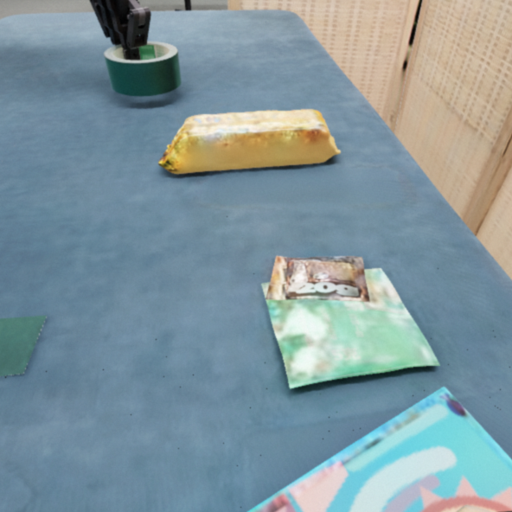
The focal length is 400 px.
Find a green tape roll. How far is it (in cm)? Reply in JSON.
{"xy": [155, 64], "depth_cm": 53.4}
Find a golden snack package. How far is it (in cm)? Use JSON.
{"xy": [206, 147], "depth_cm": 41.5}
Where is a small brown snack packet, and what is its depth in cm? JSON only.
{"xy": [347, 272], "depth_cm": 31.7}
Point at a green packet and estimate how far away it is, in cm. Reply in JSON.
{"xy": [305, 347], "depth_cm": 26.3}
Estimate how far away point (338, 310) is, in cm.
28.6
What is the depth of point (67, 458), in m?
0.217
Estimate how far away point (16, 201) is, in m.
0.396
